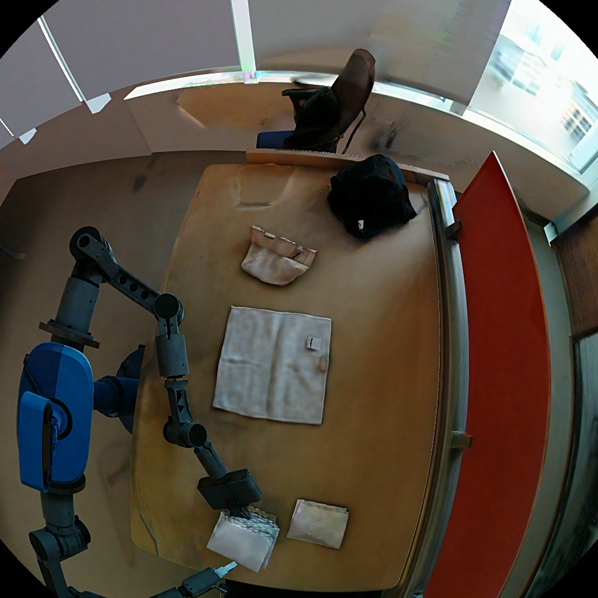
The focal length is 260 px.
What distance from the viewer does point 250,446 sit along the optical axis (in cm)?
64.4

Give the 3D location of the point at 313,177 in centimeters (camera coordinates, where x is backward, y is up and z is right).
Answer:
(-95.1, 47.0, 5.6)

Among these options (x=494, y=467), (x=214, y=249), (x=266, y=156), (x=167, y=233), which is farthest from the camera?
(x=167, y=233)

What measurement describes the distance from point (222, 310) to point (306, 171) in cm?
62.6

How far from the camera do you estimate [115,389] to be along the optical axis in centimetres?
74.4

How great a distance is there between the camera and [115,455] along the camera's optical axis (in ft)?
3.995

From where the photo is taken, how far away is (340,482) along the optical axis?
23.87 inches

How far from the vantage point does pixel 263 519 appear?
0.553 metres

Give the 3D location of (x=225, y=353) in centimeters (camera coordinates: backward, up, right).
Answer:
(-72.3, -15.4, -20.9)

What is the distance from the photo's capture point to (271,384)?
69.5 centimetres

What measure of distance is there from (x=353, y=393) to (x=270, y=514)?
17.09 inches

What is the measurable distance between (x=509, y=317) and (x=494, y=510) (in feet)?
1.504

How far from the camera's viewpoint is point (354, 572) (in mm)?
488

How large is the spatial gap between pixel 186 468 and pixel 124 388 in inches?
15.52

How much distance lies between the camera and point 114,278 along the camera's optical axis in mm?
574

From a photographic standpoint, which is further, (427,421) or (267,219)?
(267,219)

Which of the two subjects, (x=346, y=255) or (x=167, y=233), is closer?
(x=346, y=255)
